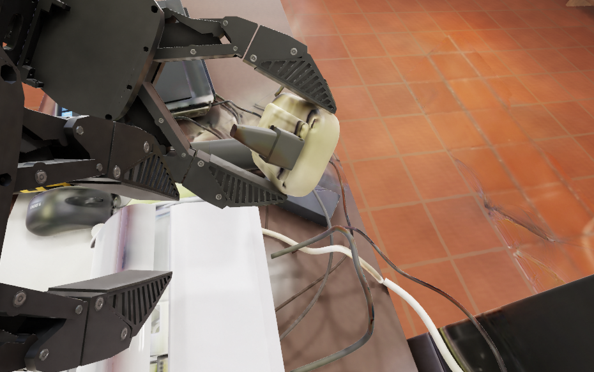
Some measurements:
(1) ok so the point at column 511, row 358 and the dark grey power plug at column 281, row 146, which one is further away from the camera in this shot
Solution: the point at column 511, row 358
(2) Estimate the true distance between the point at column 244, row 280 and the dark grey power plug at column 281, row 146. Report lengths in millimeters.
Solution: 136 millimeters
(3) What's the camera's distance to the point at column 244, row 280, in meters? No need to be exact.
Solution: 0.28 meters
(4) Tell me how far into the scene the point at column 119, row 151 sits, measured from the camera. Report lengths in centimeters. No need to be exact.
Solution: 13 centimeters
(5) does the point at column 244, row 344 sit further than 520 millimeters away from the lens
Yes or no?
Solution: no
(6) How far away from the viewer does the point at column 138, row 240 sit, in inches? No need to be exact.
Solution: 11 inches
